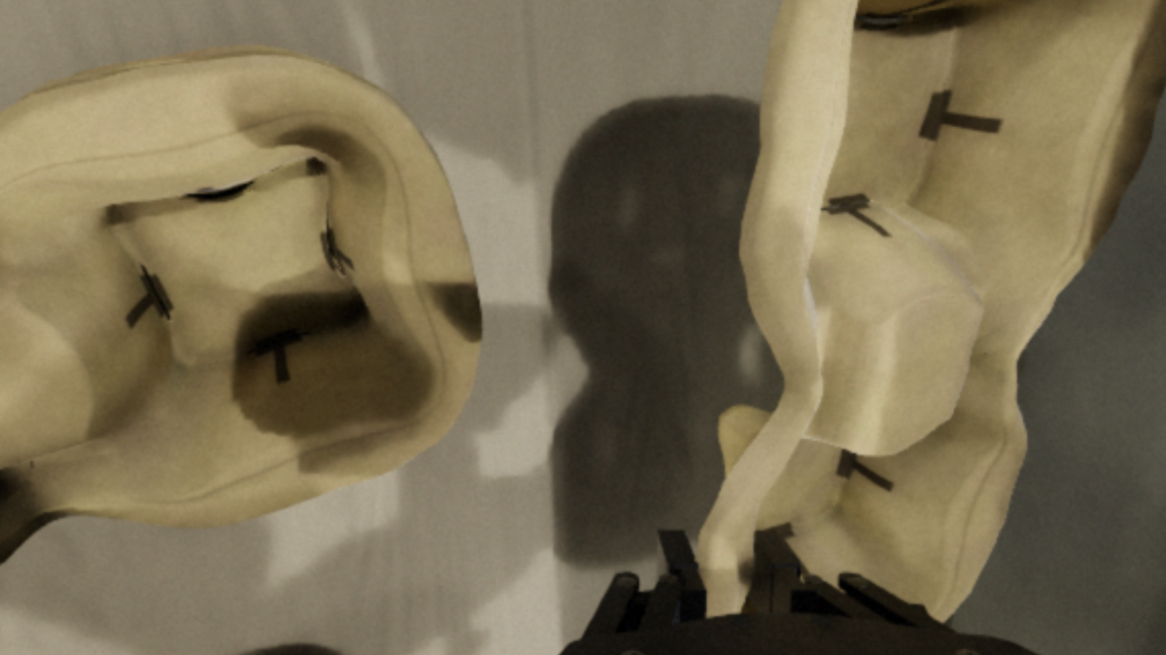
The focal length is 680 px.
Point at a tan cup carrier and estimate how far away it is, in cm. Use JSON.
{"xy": [35, 262], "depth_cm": 14.7}
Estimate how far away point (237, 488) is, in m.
0.171
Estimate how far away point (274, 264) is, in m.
0.185
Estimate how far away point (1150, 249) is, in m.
0.345
